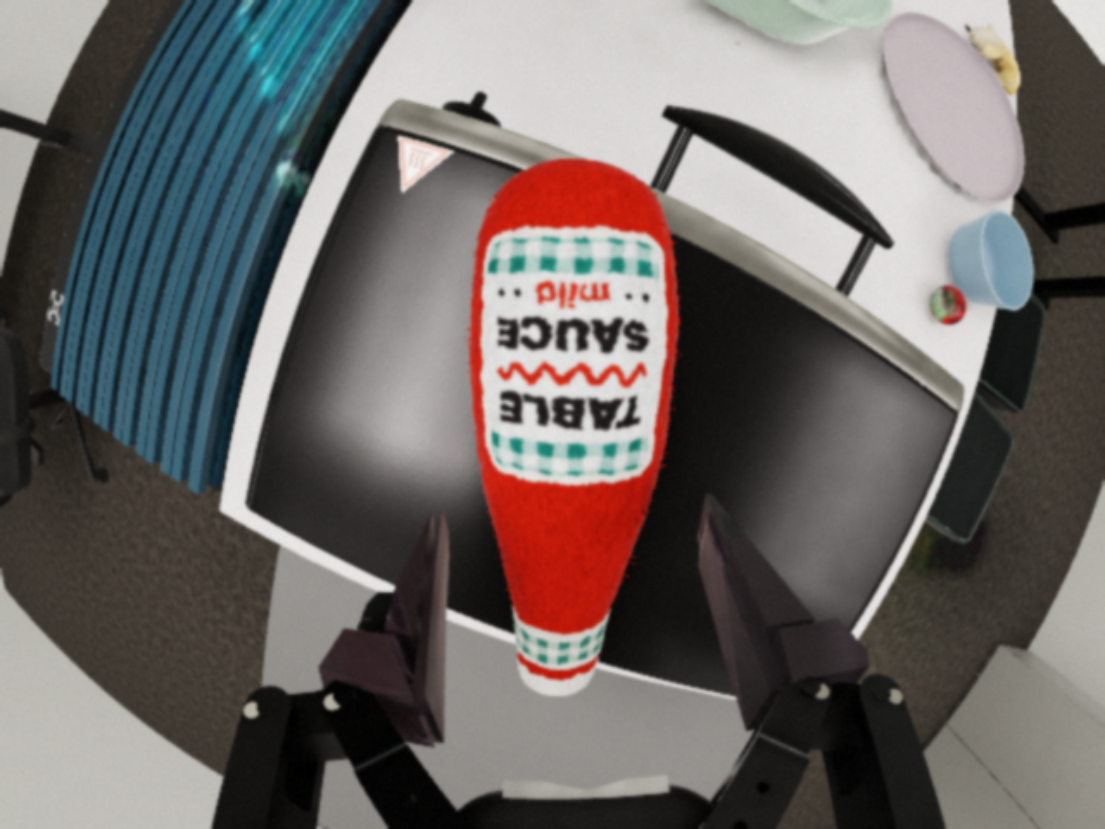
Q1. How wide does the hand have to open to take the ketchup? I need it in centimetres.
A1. 6.7

